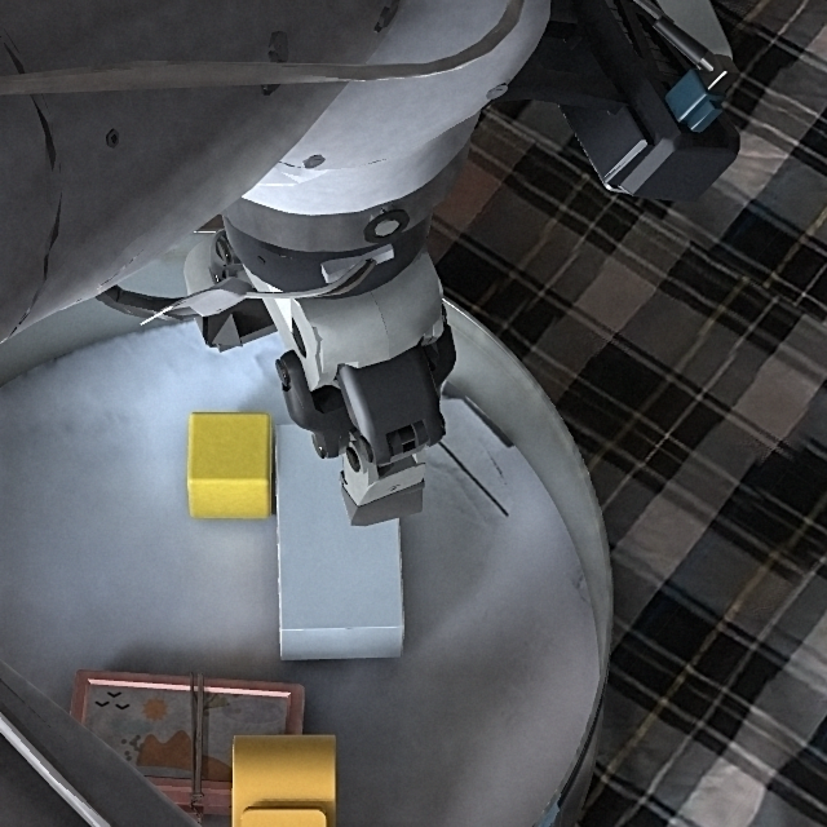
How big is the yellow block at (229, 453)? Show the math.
True size ≈ 3.6 cm
Endpoints: (229, 412), (229, 518)
Apparent size = 518 − 412 = 106 px
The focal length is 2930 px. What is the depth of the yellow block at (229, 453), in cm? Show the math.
Distance = focal length × true size ÷ apparent size = 2930 × 3.6 ÷ 106 = 99.5 cm
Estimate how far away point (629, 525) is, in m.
1.001
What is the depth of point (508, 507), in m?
0.994
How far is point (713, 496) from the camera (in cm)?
100.7
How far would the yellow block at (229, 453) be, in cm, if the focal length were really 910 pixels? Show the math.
Distance = focal length × true size ÷ apparent size = 910 × 3.6 ÷ 106 = 30.9 cm
